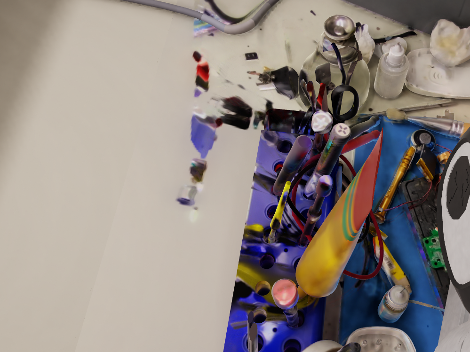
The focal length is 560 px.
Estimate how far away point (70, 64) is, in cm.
67.7
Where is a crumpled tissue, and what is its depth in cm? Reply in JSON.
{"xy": [450, 43], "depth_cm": 65.1}
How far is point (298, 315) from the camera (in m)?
0.447
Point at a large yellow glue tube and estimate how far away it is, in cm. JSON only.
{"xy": [338, 232], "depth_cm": 34.1}
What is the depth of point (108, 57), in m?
0.682
